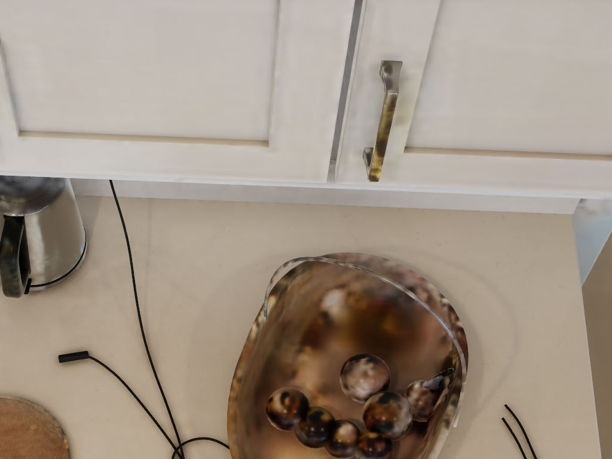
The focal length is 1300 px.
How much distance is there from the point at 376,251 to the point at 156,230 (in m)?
0.312

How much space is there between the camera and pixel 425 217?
6.191 feet

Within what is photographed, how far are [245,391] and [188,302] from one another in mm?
179

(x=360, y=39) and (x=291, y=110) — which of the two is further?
(x=291, y=110)

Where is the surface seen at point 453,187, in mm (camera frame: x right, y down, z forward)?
(145, -41, 1277)

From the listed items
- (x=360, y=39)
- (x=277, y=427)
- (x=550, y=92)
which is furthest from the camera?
(x=277, y=427)

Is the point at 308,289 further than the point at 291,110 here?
Yes

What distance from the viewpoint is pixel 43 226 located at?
5.465 ft

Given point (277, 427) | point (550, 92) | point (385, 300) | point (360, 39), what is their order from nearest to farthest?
point (360, 39), point (550, 92), point (277, 427), point (385, 300)

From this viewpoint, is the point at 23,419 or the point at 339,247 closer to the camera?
the point at 23,419

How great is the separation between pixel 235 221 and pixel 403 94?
0.748m

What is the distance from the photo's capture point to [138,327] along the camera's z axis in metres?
1.766

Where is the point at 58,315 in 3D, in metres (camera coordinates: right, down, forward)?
(-0.336, 0.116, 1.767)

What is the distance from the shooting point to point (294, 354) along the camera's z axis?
1.756 metres

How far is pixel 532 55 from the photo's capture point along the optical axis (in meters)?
1.109

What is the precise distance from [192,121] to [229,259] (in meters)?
0.649

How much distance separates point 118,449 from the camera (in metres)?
1.678

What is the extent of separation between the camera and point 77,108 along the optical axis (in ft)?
3.865

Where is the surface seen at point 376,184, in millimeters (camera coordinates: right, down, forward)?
(69, -44, 1272)

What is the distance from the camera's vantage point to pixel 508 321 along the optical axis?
5.943ft

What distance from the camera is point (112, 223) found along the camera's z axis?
6.055ft

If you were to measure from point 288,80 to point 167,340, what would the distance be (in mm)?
711

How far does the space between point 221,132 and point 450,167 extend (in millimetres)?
222
